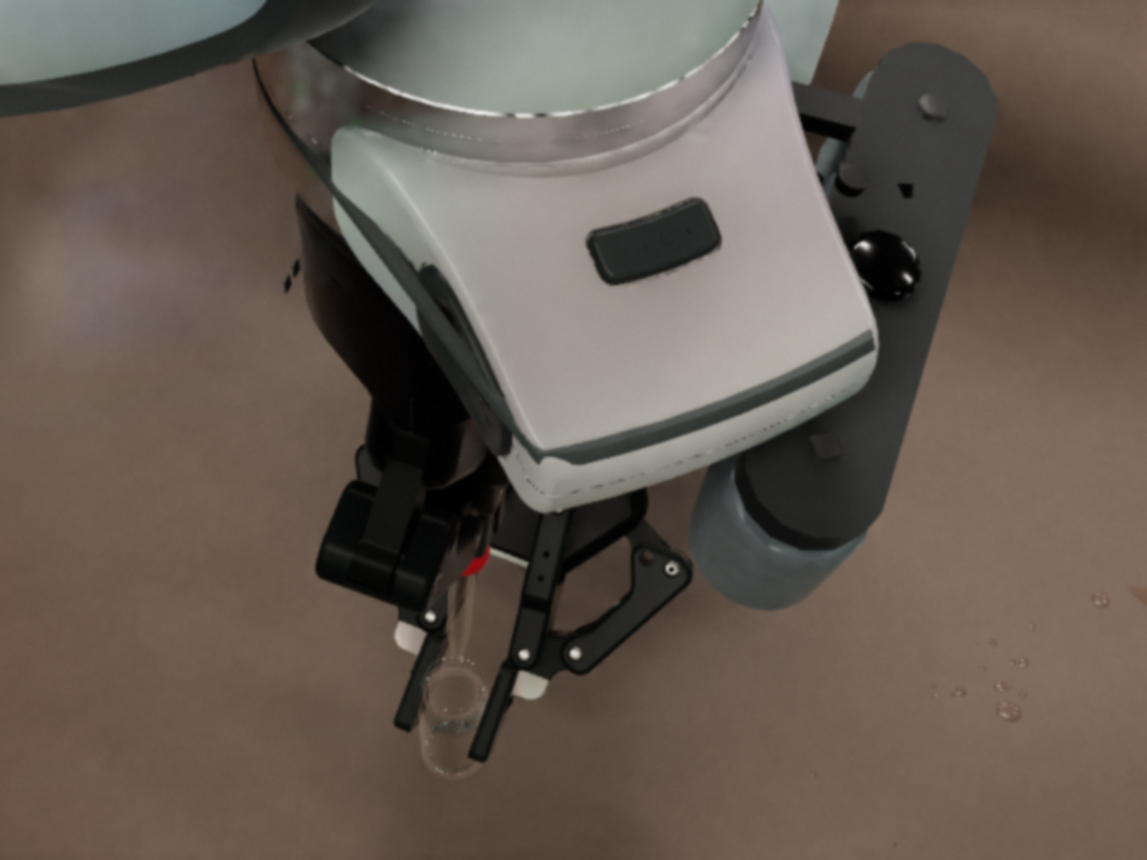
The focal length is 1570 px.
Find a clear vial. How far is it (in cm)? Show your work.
Position in the image: (465, 702)
Edges: (418, 714), (480, 720)
Span in pixels = √((480 − 418)² + (720 − 714)²) = 62 px
Real span ≈ 2.3 cm
Depth = focal length × real span ÷ span in pixels = 1570 × 2.3 ÷ 62 = 58.2 cm
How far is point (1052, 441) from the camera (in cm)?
77.3
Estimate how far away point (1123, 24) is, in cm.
92.0
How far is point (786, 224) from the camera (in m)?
0.256
